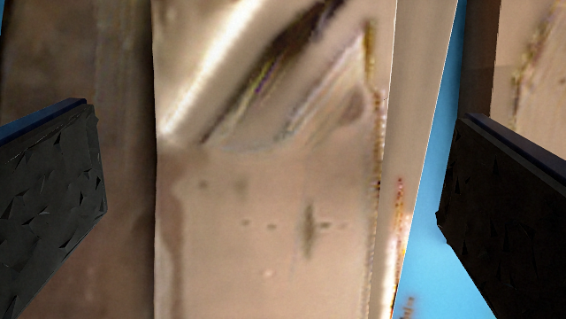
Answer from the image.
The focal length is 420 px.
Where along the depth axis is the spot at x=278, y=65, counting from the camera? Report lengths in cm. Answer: 9.5 centimeters
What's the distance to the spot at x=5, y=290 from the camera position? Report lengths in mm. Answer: 61 millimeters
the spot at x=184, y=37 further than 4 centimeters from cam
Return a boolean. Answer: True
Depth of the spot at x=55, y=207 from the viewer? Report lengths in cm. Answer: 7.2 centimeters
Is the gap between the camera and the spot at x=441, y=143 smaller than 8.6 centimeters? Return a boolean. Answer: False
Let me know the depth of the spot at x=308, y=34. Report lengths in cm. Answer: 9.5 centimeters
